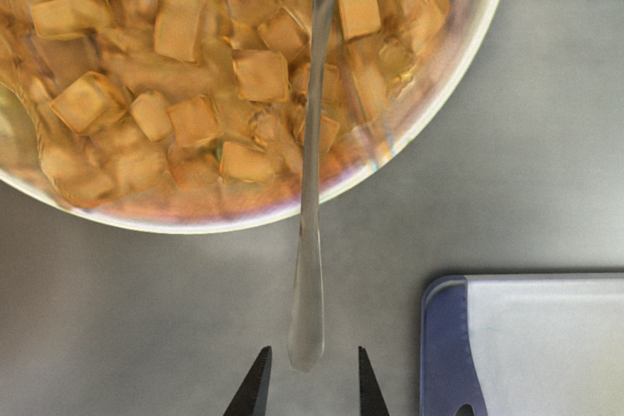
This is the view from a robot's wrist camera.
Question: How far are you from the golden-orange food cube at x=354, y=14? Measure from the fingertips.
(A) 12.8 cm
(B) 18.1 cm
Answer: A

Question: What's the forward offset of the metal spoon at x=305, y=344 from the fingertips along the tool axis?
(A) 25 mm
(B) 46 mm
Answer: A

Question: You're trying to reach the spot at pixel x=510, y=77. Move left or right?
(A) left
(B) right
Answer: B

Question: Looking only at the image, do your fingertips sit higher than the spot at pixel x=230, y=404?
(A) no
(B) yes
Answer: B

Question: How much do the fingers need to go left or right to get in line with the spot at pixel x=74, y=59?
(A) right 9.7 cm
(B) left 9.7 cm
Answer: B

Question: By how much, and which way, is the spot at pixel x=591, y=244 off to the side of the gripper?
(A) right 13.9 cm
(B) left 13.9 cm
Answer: A

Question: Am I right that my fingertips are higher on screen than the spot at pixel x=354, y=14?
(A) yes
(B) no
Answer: B

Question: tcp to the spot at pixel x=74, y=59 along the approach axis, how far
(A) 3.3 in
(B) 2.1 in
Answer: A

